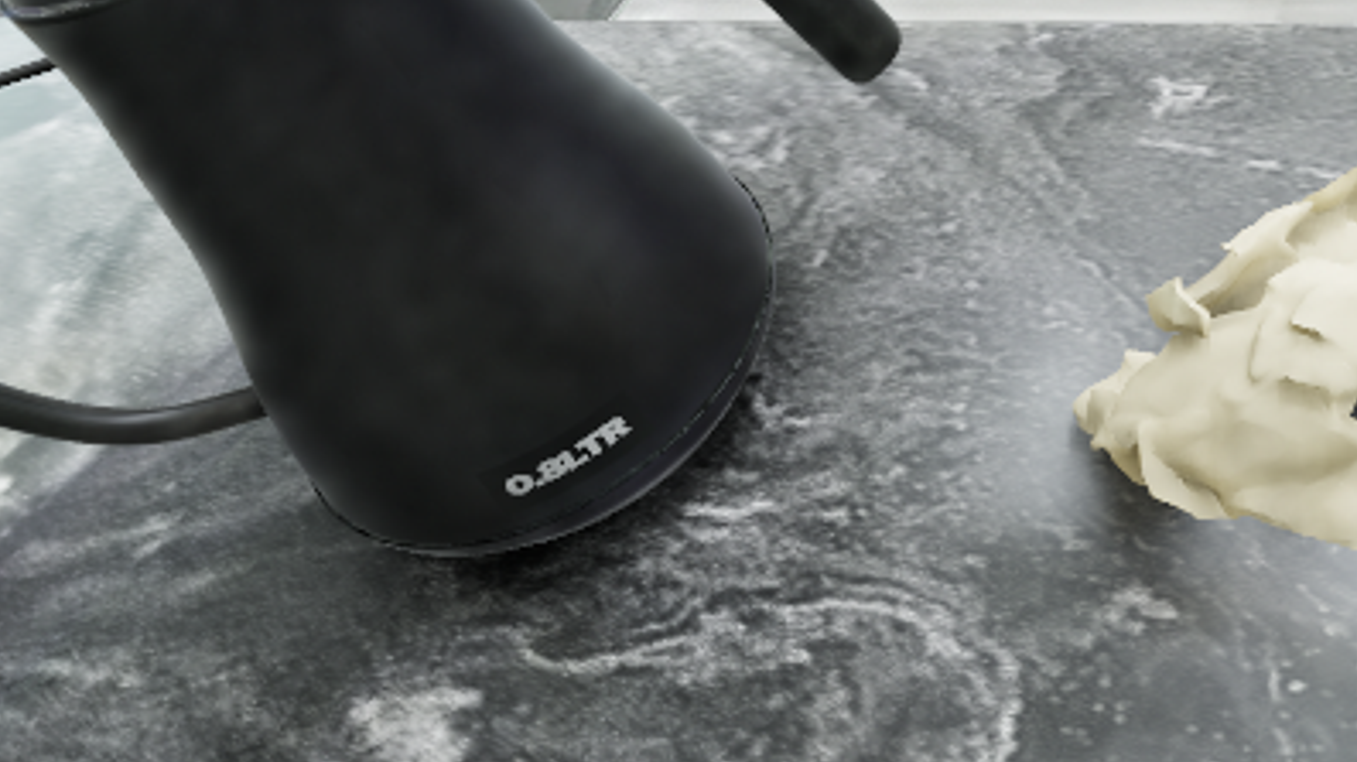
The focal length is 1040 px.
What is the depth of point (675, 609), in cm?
25.8
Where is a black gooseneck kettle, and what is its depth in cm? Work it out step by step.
Location: (408, 210)
Edges: (75, 6), (765, 216)
Span in pixels = √((765 - 75)² + (216 - 6)²) = 721 px
Real span ≈ 16.1 cm
Distance from the camera = focal length × real span / span in pixels = 1040 × 16.1 / 721 = 23.2 cm
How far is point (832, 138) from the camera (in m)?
0.35
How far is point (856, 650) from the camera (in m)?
0.24
